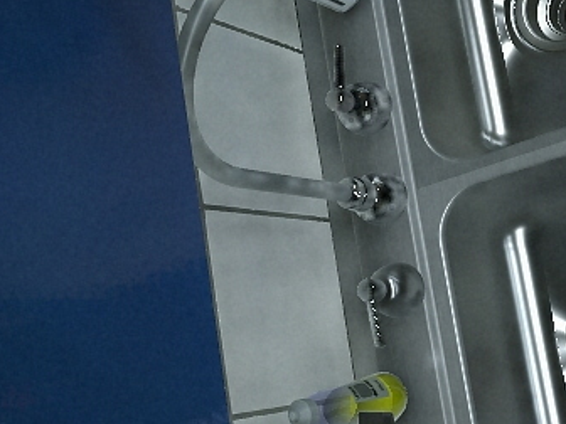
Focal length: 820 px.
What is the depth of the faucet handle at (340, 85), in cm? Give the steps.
Physical size ≈ 7.0 cm
Endpoints: (340, 45), (340, 112)
Size in pixels = 112 - 45 = 67 px
Depth = focal length · physical size / size in pixels = 820 · 7.0 / 67 = 85.7 cm
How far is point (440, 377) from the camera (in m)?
0.844
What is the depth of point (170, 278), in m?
0.234
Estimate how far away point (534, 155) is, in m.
0.784
